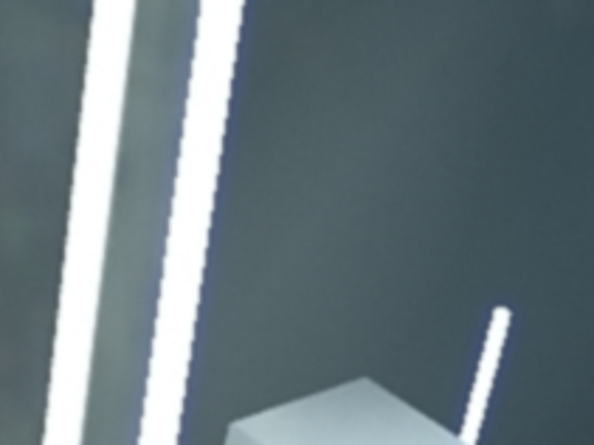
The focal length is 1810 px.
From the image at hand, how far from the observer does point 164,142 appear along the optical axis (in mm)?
1158

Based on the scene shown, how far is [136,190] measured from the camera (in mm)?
1158

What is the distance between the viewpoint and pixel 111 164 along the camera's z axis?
1.14m

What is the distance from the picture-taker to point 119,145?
1130 mm

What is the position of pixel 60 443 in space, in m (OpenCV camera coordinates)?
(-0.162, 0.151, 1.245)

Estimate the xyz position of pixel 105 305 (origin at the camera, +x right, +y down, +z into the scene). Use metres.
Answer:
(-0.125, 0.054, 1.185)

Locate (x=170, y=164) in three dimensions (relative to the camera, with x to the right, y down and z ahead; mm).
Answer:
(-82, -37, 1171)

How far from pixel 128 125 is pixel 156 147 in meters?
0.03

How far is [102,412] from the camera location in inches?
48.44

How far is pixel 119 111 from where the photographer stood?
44.10 inches

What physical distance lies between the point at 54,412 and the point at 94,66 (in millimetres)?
257

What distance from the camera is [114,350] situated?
47.67 inches

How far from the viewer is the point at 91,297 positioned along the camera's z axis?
3.881 ft

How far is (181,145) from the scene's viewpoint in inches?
46.09
